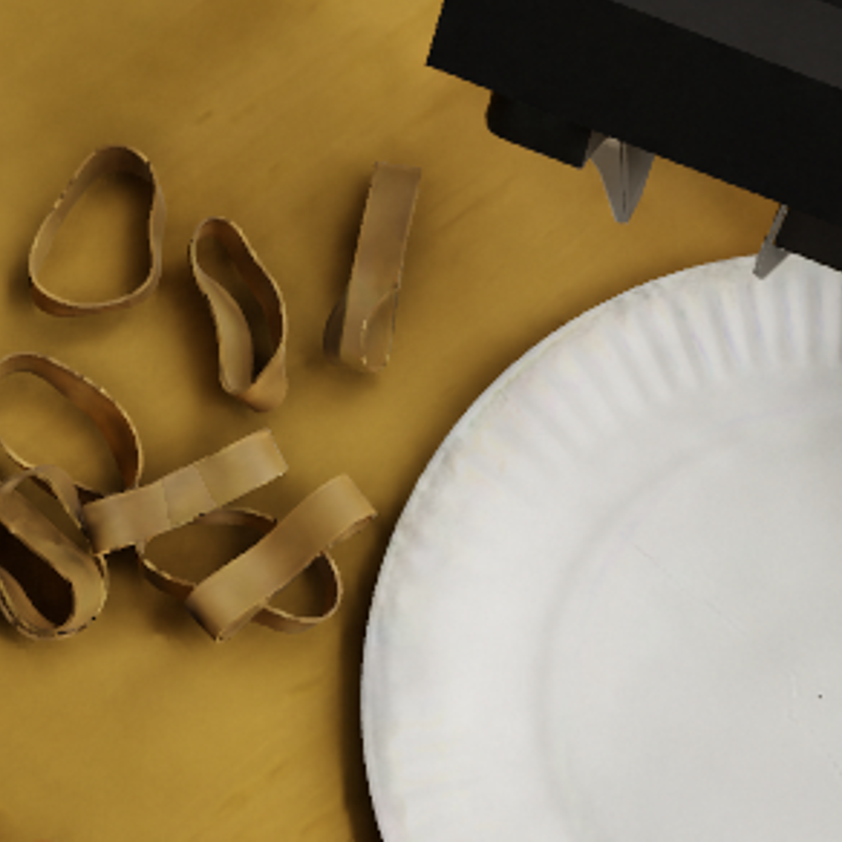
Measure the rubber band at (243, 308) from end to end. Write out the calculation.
Actual size ≈ 5.3 cm
Endpoints: (219, 216), (270, 411)
Apparent size = sqrt((270 - 219)^2 + (411 - 216)^2) = 202 px
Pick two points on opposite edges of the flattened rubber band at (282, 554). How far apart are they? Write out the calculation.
Actual size ≈ 5.1 cm
Endpoints: (199, 624), (359, 490)
Apparent size = sqrt((359 - 199)^2 + (624 - 490)^2) = 209 px
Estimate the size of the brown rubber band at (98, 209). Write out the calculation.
Actual size ≈ 4.6 cm
Endpoints: (98, 147), (98, 314)
Apparent size = 314 - 147 = 167 px
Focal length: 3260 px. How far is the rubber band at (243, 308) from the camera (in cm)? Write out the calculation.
Depth = focal length * actual size / apparent size = 3260 * 5.3 / 202 = 85.5 cm
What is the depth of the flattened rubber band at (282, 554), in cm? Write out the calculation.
Depth = focal length * actual size / apparent size = 3260 * 5.1 / 209 = 79.6 cm
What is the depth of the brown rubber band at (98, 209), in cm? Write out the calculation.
Depth = focal length * actual size / apparent size = 3260 * 4.6 / 167 = 89.8 cm
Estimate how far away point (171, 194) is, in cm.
86.0
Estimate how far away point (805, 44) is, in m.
0.541
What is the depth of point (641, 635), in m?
0.819
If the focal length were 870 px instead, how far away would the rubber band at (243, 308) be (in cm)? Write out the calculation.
Depth = focal length * actual size / apparent size = 870 * 5.3 / 202 = 22.8 cm
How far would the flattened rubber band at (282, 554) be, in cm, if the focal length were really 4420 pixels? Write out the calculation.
Depth = focal length * actual size / apparent size = 4420 * 5.1 / 209 = 107.9 cm
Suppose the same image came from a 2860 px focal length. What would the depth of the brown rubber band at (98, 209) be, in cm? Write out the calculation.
Depth = focal length * actual size / apparent size = 2860 * 4.6 / 167 = 78.8 cm
